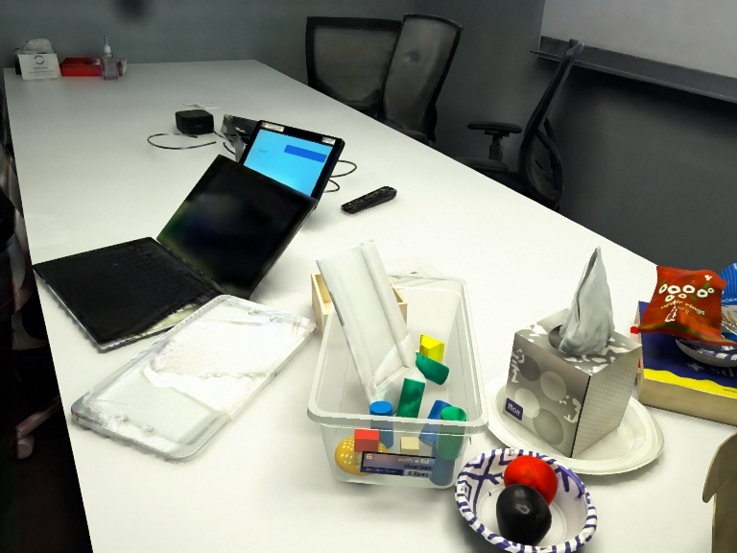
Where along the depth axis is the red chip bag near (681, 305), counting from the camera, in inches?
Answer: 35.4 inches
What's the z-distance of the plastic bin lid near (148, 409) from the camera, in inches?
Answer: 33.0 inches
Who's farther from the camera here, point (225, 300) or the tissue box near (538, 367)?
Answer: point (225, 300)
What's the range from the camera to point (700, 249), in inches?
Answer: 95.8 inches
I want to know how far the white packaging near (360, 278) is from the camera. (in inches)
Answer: 34.1 inches
